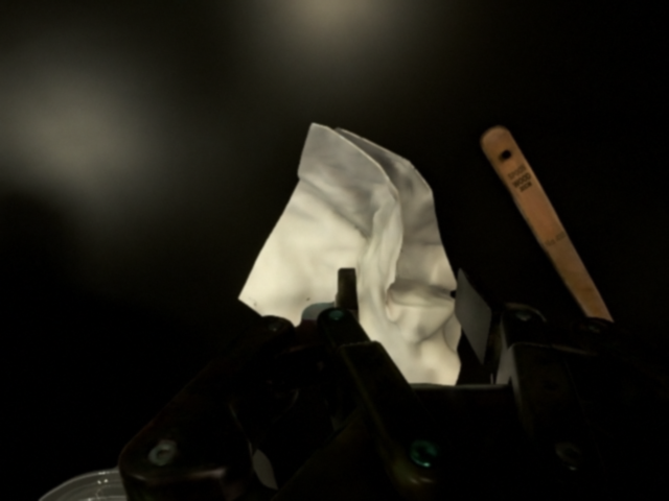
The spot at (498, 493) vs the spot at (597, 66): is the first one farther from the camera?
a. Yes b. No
b
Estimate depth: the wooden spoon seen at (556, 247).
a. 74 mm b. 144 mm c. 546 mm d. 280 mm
d
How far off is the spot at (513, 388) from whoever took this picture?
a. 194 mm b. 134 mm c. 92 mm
c
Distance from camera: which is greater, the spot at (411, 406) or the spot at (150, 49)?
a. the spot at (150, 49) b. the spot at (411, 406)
a
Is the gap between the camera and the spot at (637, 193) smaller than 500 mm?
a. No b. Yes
b
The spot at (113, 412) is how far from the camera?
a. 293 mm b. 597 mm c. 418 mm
a
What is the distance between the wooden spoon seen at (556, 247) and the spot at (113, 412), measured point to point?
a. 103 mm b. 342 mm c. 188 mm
b
